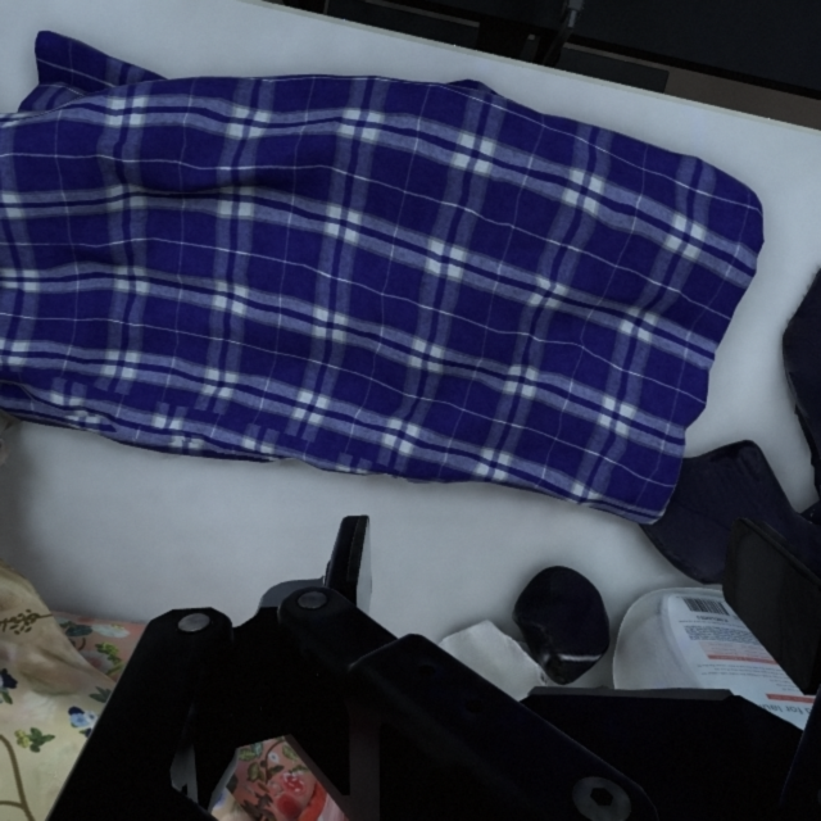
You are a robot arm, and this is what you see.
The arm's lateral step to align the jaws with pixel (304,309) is 11.1 centimeters left.
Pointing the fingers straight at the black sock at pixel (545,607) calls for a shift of 6.6 centimeters right and 20.2 centimeters down.
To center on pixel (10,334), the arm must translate left.
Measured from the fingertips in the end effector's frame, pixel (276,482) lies 14.5 centimeters left, 11.6 centimeters down and 31.6 centimeters forward.
